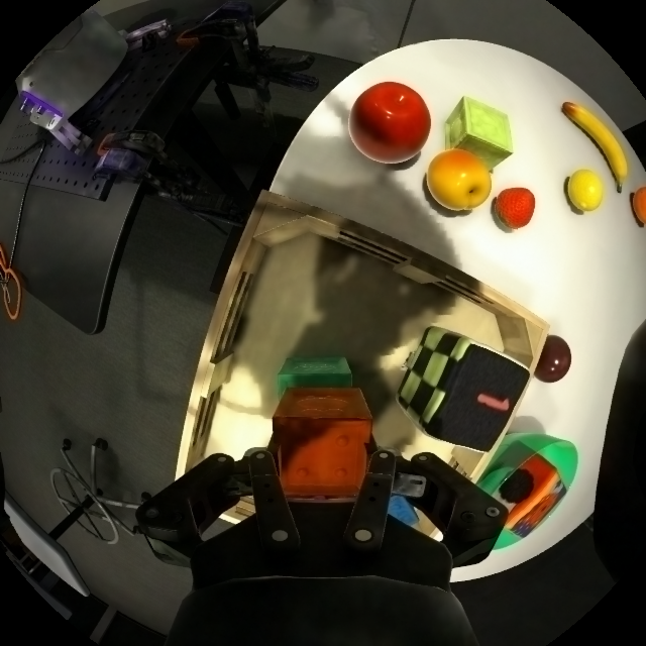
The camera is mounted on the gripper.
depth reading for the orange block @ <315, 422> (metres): 0.135
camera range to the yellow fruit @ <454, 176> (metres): 0.180
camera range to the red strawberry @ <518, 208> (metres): 0.196
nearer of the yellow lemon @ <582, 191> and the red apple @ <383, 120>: red apple
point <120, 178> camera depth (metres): 0.210
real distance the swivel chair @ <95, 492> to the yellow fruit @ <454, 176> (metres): 1.881
